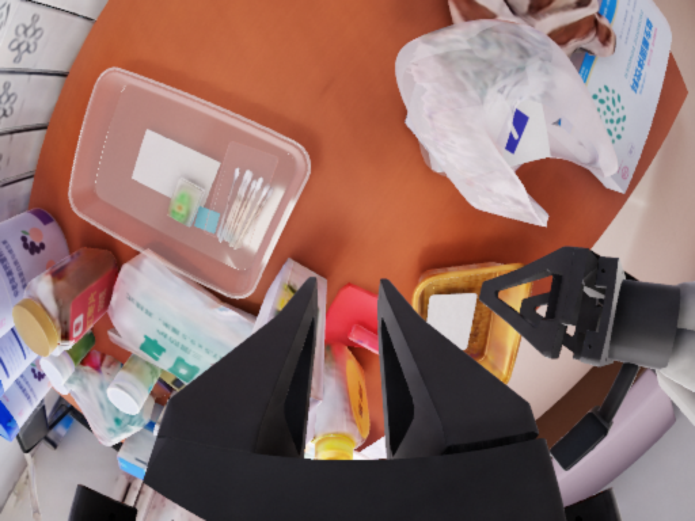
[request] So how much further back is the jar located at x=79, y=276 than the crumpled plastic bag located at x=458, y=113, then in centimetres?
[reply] 6
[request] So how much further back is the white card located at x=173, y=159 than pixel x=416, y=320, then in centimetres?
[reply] 19
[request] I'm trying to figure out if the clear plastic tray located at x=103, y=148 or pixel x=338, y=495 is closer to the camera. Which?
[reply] pixel x=338, y=495
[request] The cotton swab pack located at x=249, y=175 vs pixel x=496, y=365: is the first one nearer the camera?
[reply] yes
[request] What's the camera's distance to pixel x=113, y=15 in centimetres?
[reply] 20
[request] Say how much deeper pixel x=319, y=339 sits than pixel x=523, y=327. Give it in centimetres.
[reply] 6
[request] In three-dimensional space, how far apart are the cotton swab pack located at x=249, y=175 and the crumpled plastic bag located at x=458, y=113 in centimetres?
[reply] 19
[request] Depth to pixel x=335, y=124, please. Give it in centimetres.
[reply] 27
